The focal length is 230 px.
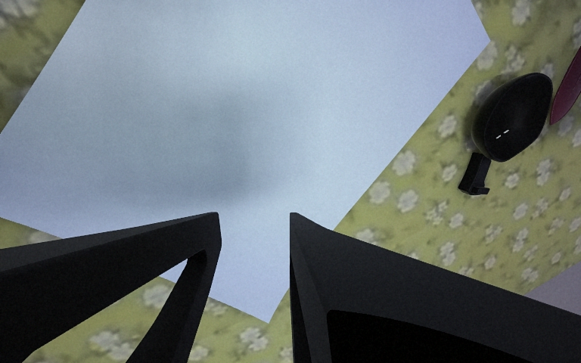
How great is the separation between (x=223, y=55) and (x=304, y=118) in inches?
2.49

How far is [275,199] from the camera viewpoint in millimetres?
174

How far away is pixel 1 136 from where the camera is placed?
0.12 m

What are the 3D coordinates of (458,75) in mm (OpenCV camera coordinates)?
(136, -86, 183)

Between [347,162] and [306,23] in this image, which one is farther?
[347,162]

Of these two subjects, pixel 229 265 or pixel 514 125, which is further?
pixel 514 125

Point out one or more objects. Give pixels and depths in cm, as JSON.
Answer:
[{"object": "black rounded container", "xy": [526, 114], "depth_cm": 20.6}]

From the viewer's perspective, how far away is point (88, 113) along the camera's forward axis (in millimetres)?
124

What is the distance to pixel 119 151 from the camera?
135 millimetres

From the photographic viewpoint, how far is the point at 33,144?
0.12 meters

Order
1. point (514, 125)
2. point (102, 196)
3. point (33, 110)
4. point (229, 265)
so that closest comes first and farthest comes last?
point (33, 110), point (102, 196), point (229, 265), point (514, 125)

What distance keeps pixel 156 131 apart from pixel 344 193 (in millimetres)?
143

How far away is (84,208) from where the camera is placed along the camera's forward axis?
0.456 feet

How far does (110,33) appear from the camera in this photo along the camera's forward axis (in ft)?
0.38

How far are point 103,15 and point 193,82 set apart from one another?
48 mm

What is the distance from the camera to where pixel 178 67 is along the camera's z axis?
0.424ft

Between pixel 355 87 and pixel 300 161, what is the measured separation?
2.59 inches

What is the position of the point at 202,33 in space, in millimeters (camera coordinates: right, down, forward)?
(-50, -83, 127)
